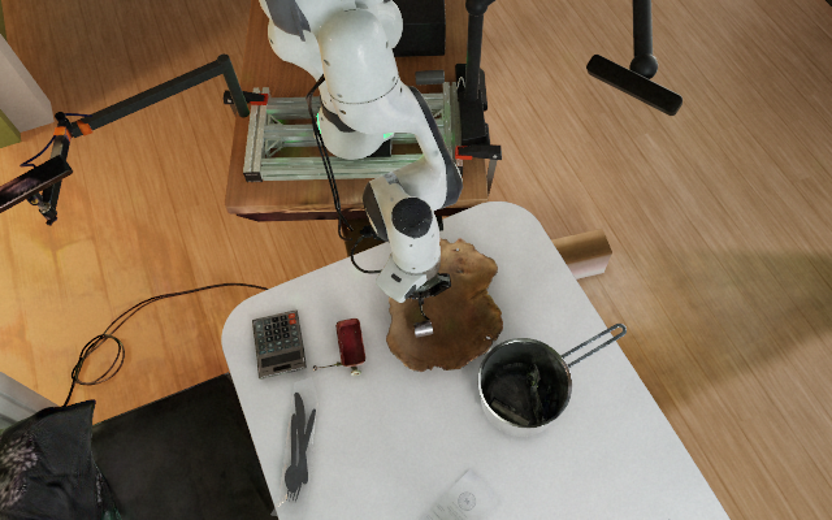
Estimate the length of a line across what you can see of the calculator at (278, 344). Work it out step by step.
Actual size ~ 9.7 cm
Endpoints: (256, 348), (302, 340)
Size in pixels = sqrt((302 - 256)**2 + (348 - 340)**2) = 47 px
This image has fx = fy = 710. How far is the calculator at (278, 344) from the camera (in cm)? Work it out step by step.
Depth = focal length * actual size / size in pixels = 710 * 9.7 / 47 = 146.5 cm
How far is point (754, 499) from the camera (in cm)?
200.9
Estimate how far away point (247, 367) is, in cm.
147.5
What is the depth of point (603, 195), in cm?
251.2
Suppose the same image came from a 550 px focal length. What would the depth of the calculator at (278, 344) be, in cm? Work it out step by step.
Depth = focal length * actual size / size in pixels = 550 * 9.7 / 47 = 113.5 cm
